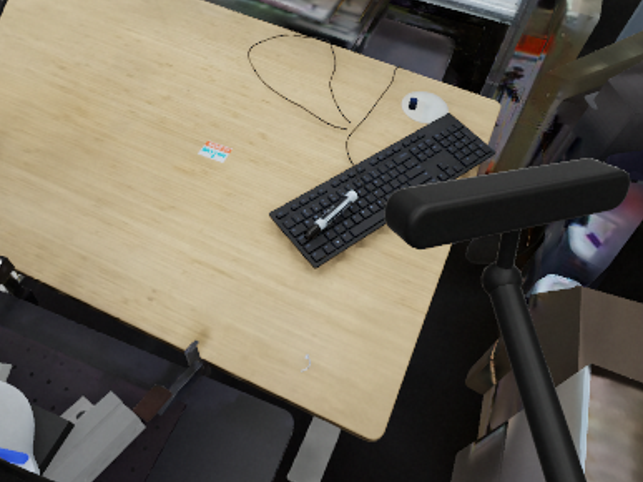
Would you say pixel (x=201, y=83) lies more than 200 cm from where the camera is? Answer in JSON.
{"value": false}

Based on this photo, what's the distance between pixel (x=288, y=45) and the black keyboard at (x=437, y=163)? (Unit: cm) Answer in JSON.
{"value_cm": 45.4}

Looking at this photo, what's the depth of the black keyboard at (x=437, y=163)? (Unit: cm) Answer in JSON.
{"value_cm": 92.1}

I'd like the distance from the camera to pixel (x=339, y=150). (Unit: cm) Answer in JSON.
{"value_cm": 94.5}

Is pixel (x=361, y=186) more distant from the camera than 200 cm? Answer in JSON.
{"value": false}

